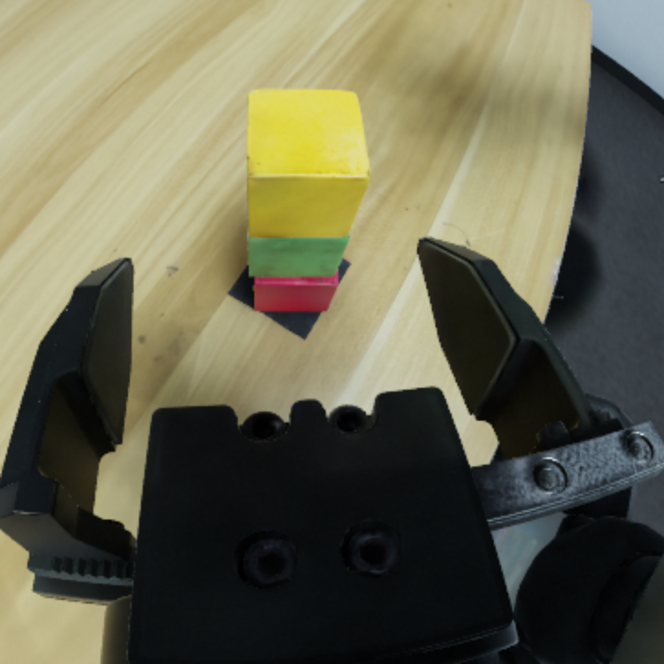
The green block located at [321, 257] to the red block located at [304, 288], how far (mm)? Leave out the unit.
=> 27
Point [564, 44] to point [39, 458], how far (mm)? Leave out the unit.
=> 545
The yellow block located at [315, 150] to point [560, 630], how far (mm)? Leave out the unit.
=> 362
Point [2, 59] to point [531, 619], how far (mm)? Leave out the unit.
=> 658
